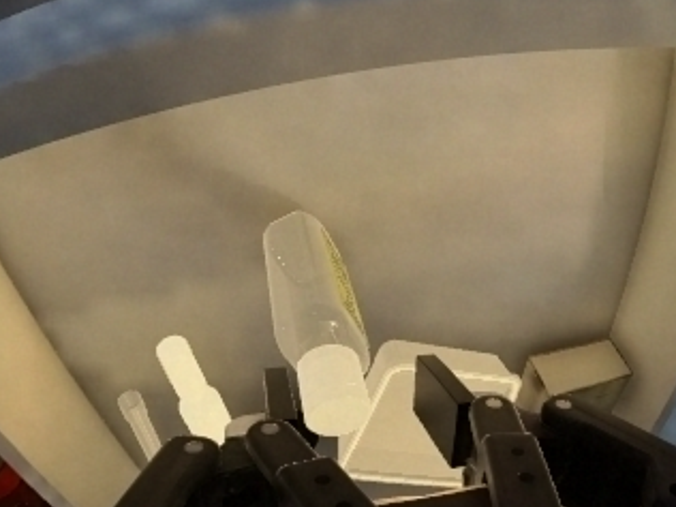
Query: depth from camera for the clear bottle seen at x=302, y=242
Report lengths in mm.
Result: Approximately 208 millimetres
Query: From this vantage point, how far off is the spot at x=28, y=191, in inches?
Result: Approximately 7.9 inches
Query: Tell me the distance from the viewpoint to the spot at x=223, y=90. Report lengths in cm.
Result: Approximately 7.3 centimetres
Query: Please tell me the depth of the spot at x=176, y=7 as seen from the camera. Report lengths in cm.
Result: Approximately 7.0 centimetres
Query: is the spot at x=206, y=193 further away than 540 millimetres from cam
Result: No
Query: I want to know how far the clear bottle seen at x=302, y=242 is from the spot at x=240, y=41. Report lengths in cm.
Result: Approximately 14.1 centimetres
